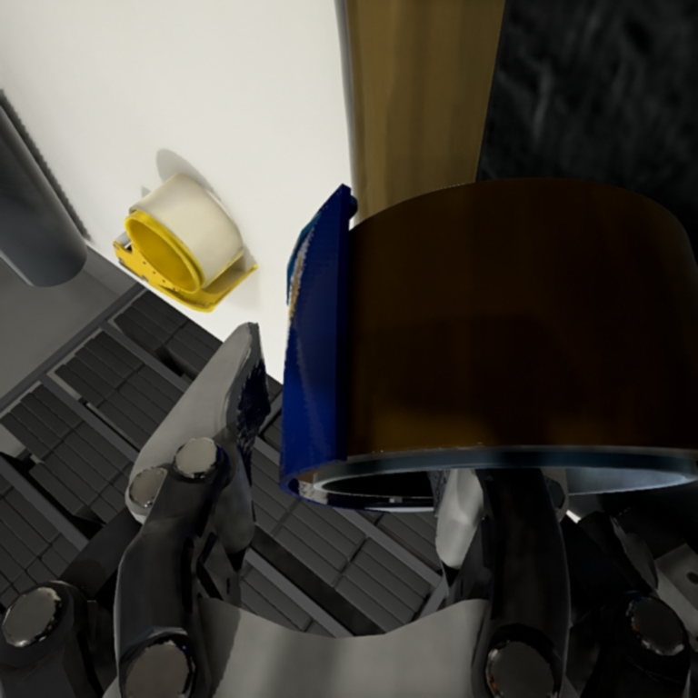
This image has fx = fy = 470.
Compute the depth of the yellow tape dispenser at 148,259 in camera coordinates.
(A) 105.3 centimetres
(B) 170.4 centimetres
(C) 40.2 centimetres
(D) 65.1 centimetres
C
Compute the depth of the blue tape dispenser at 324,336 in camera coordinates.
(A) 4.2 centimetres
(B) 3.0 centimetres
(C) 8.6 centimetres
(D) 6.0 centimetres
C
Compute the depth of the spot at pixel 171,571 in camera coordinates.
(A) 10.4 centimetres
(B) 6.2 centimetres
B
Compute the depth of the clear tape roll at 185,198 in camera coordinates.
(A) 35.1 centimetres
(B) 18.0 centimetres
A
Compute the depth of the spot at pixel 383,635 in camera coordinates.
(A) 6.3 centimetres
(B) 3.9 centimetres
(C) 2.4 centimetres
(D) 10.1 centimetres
A
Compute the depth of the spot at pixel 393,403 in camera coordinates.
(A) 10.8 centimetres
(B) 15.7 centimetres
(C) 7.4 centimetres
C
